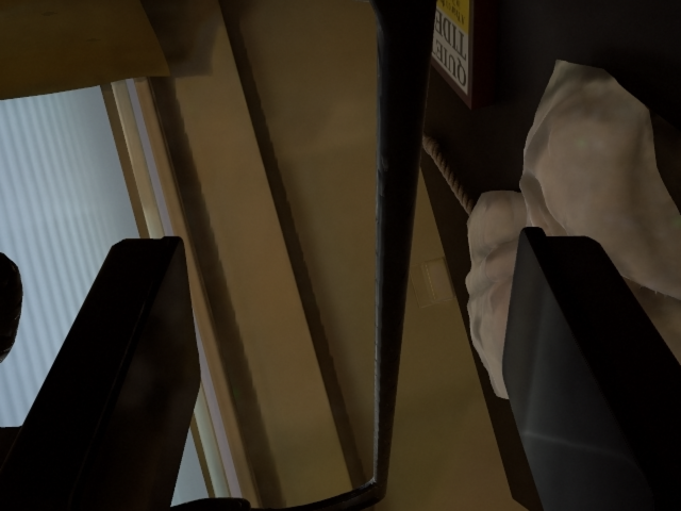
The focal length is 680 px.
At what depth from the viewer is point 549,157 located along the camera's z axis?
1.203 feet

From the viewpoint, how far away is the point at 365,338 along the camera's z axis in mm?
1144

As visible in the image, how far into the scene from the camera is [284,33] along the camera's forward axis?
118.5 centimetres

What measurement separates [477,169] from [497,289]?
5.25 inches

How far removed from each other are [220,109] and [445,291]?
47.8 cm

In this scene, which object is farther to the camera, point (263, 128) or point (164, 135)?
point (263, 128)

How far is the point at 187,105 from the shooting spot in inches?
44.17

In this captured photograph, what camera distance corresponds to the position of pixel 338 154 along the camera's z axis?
3.845 feet

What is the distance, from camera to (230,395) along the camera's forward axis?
103.5cm

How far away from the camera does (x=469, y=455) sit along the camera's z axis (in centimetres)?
114.1

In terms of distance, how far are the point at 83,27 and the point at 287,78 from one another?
1.116 feet

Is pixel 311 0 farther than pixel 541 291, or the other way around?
pixel 311 0

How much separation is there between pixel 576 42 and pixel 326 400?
79.7 centimetres

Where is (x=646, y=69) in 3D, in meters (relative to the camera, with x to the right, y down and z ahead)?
(0.155, -0.094, 0.345)

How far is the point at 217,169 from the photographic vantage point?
43.93 inches

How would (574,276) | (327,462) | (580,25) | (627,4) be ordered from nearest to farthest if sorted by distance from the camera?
1. (574,276)
2. (627,4)
3. (580,25)
4. (327,462)

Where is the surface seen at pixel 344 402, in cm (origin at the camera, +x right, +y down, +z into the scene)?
(0.6, 24.4, 112.9)
